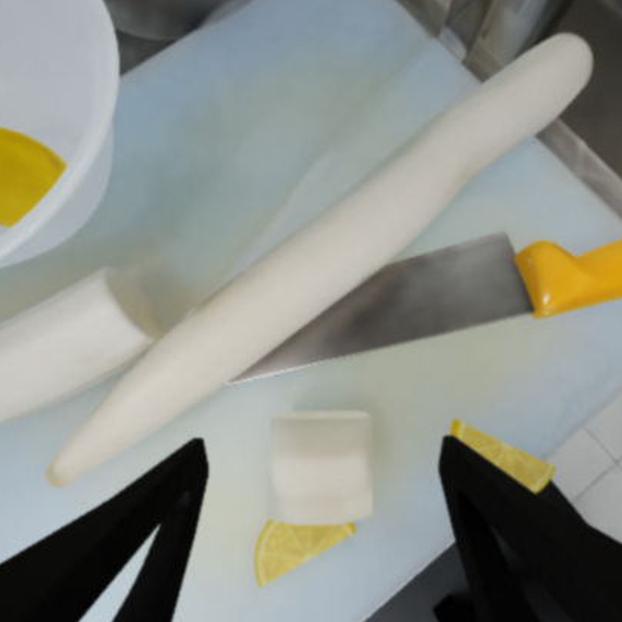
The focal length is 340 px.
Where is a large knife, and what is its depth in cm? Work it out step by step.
Location: (388, 307)
Edges: (495, 233), (513, 318)
Apparent span = √((513 − 495)² + (318 − 233)²) = 87 px
Actual span ≈ 5.1 cm
Depth = focal length × actual span / apparent span = 340 × 5.1 / 87 = 19.9 cm
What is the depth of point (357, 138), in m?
0.221
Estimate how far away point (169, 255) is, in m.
0.207
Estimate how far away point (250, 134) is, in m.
0.222
